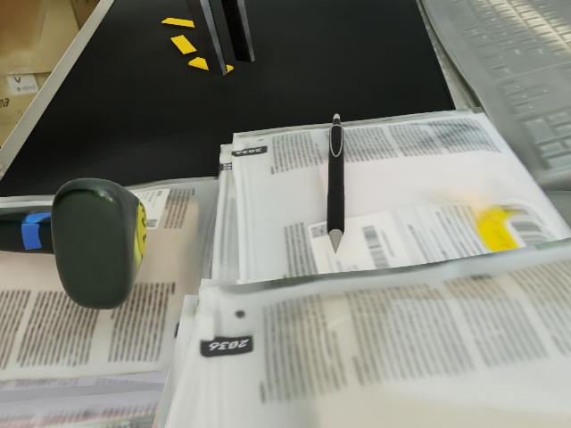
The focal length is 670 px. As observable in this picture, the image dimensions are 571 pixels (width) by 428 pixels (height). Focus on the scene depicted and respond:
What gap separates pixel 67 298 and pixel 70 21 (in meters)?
1.006

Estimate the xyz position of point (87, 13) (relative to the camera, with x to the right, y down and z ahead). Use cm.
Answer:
(-38.1, -38.6, 129.1)

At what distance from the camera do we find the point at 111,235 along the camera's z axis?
0.317 m

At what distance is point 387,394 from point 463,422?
0.087 ft

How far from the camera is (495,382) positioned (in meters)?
0.230

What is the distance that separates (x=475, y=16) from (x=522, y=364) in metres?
0.550

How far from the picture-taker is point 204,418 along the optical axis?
24.2 centimetres

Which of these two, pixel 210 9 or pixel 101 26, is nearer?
pixel 210 9

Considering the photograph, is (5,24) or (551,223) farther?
(5,24)

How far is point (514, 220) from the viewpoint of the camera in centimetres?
34.3

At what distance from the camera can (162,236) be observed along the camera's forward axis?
40.5 centimetres

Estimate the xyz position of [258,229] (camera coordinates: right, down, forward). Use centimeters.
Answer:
(-1.5, 0.8, 36.1)

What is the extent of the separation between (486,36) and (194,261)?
0.430m

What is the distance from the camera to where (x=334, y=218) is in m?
0.338

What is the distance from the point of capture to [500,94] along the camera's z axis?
0.583 meters

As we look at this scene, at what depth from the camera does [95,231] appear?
318mm

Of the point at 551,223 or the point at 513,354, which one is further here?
the point at 551,223

